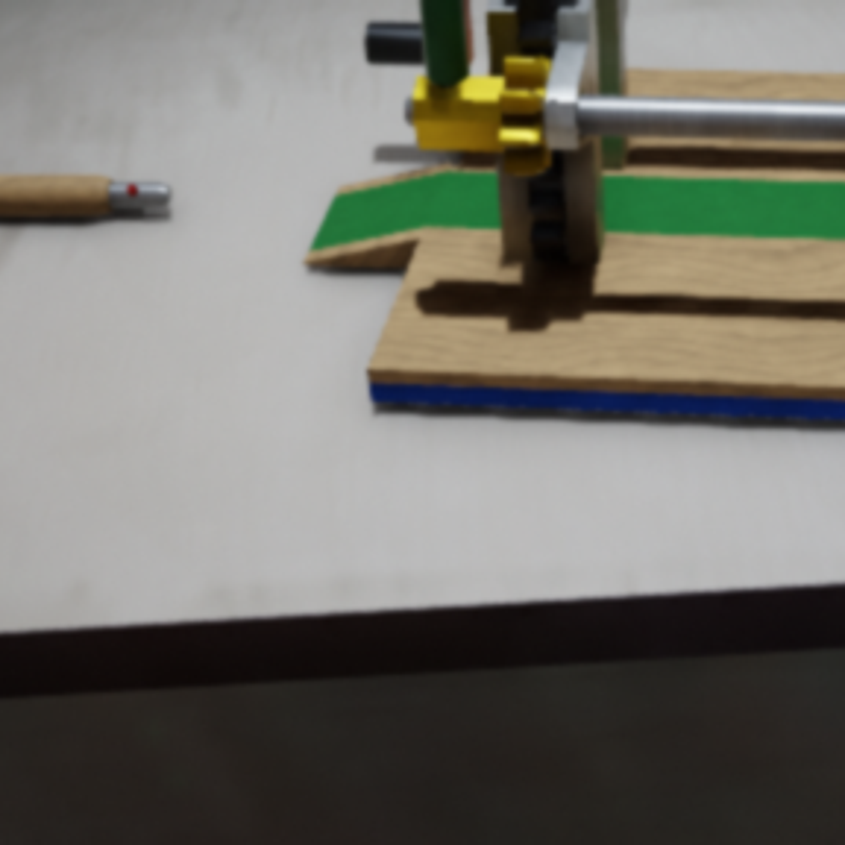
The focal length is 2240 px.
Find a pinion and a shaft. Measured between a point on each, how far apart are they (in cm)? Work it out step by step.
Pinion: at (520, 130), depth ≈ 54.5 cm
Shaft: at (699, 110), depth ≈ 54.8 cm
Gap across the image ≈ 4.4 cm
Depth gap = 54.8 − 54.5 = 0.3 cm
Straight-line distance = √(gap across the image² + depth gap²) = √(4.4² + 0.3²) = 4.4 cm
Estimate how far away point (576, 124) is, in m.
0.55
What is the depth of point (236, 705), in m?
0.51
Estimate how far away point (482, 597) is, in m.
0.50
